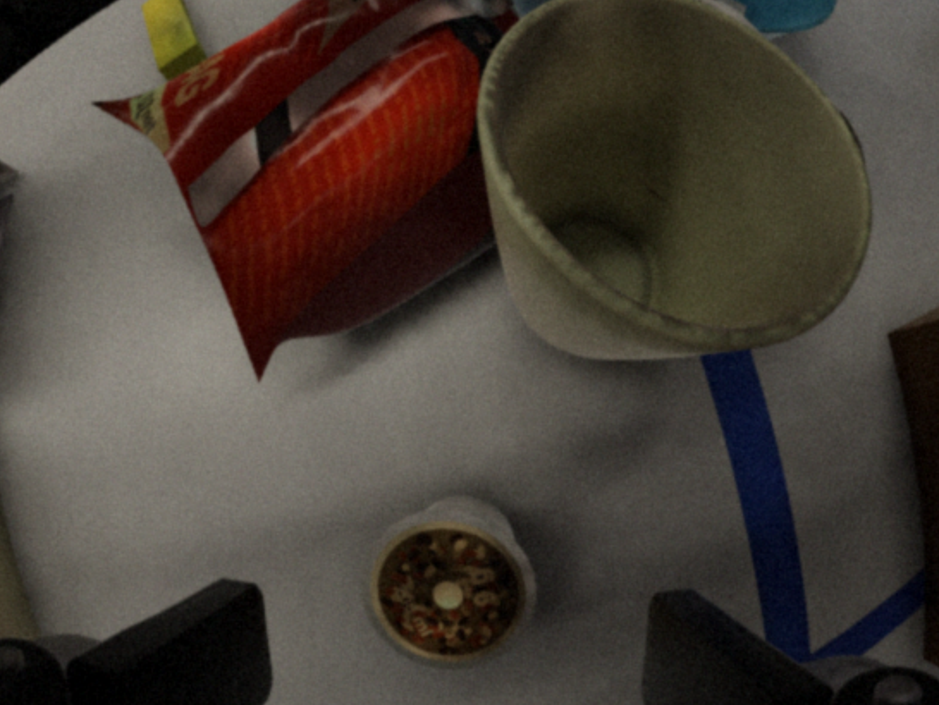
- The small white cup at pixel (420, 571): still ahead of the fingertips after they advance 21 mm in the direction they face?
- Yes
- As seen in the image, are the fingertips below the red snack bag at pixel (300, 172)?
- Yes
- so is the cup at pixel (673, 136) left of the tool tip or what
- No
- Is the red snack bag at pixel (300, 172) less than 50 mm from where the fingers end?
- No
